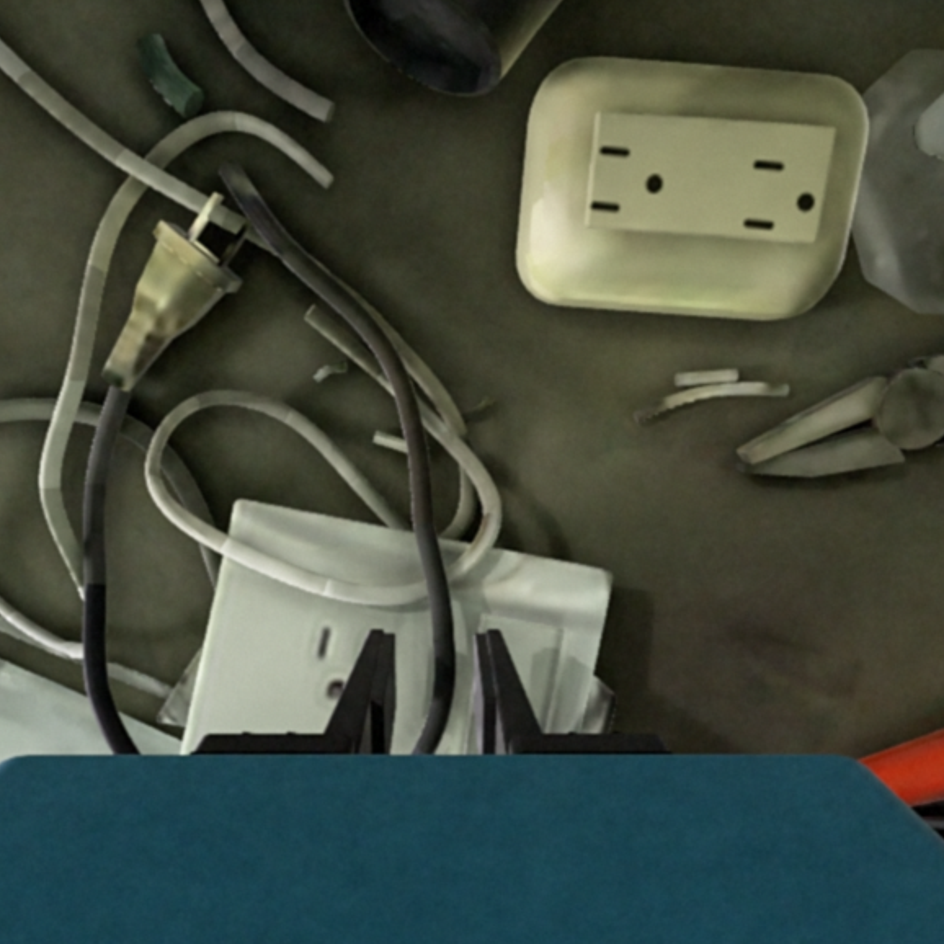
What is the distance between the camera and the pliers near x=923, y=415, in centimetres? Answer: ~22.7 cm
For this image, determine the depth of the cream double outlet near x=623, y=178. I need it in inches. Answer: ~7.5 in
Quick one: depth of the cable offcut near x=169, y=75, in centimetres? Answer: ~20.7 cm
